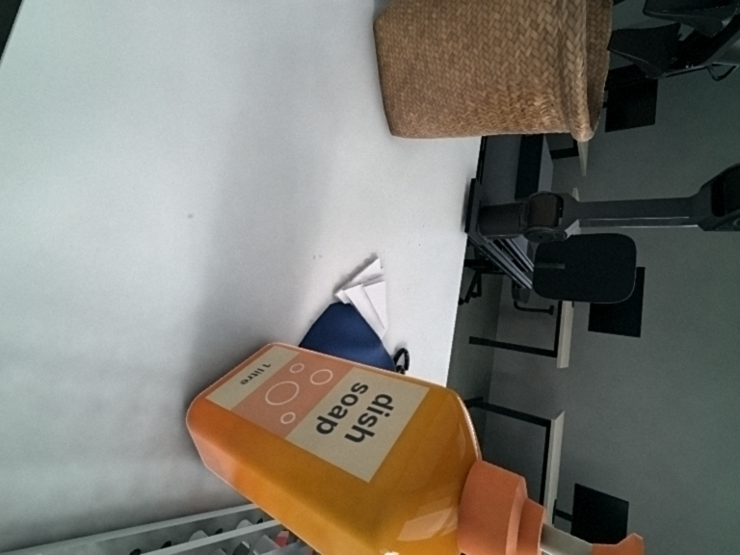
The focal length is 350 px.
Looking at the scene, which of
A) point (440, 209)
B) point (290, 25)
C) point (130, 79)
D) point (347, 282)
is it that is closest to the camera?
point (130, 79)

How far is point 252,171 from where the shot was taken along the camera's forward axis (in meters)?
0.32

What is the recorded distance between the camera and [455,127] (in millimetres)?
473

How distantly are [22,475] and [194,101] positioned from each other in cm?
28.2

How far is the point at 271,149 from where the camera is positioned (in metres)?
0.33

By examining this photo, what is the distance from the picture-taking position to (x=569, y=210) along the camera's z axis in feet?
2.46

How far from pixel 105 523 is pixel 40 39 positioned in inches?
12.62

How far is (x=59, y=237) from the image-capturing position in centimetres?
19.4

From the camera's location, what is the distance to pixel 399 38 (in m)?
0.44

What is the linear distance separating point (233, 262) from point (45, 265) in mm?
136

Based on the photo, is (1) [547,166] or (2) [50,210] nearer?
(2) [50,210]

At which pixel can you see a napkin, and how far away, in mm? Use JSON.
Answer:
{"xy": [360, 302], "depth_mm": 464}

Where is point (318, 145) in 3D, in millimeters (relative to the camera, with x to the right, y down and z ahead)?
(-62, -151, 392)

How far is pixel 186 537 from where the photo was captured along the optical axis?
0.27 m

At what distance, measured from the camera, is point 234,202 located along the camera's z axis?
30.1 centimetres

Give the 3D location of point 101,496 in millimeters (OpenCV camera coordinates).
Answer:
(-190, 155, 222)

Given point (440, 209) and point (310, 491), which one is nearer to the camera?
point (310, 491)

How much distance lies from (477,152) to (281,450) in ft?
2.71
